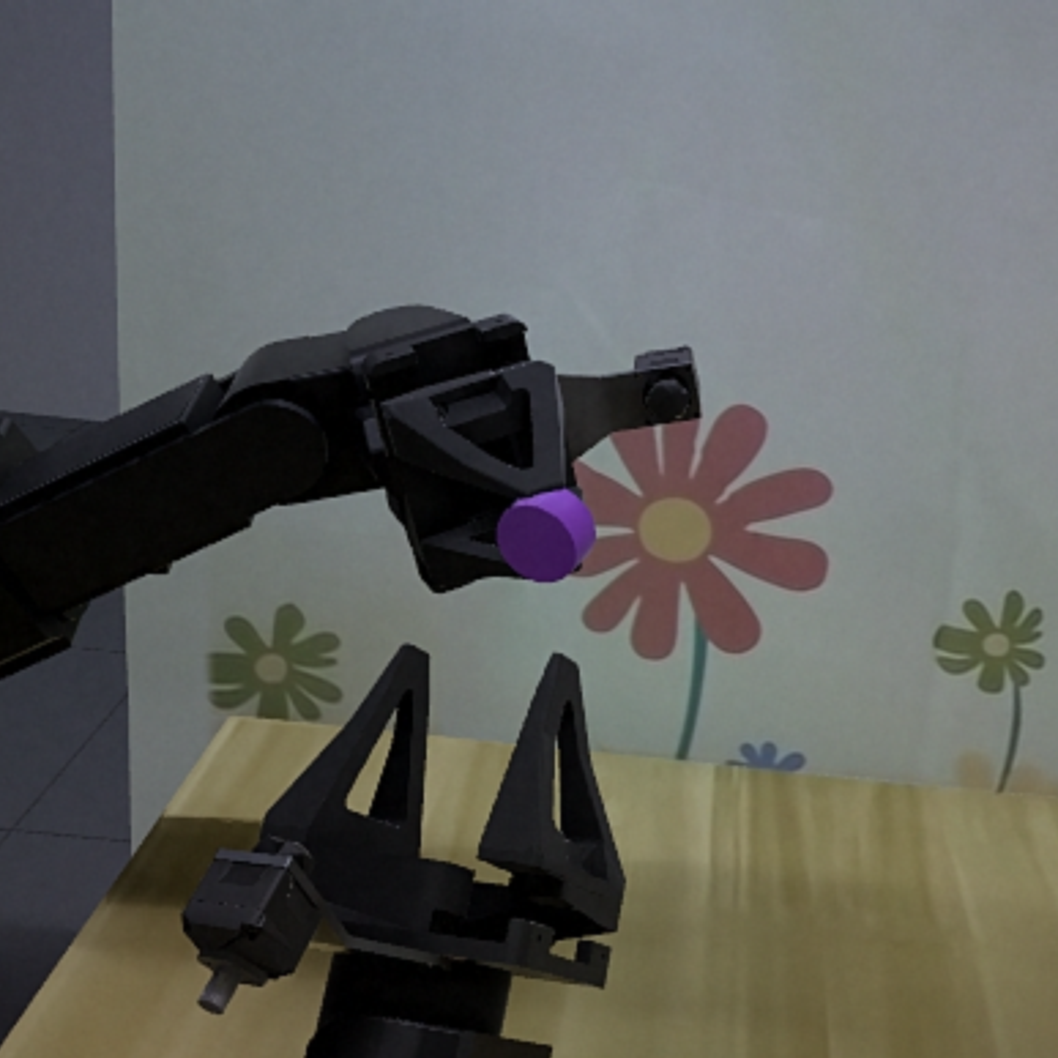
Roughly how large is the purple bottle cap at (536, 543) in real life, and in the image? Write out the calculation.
True size ≈ 3.5 cm
Endpoints: (512, 568), (580, 500)
Size in pixels = √((580 − 512)² + (568 − 500)²) = 96 px
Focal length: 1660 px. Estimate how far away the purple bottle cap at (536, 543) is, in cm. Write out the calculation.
Depth = focal length × true size / size in pixels = 1660 × 3.5 / 96 = 60.5 cm
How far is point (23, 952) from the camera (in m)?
2.003
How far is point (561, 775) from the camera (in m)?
0.548
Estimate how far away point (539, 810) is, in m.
0.503
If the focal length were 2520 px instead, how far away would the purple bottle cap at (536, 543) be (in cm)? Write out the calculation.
Depth = focal length × true size / size in pixels = 2520 × 3.5 / 96 = 91.9 cm
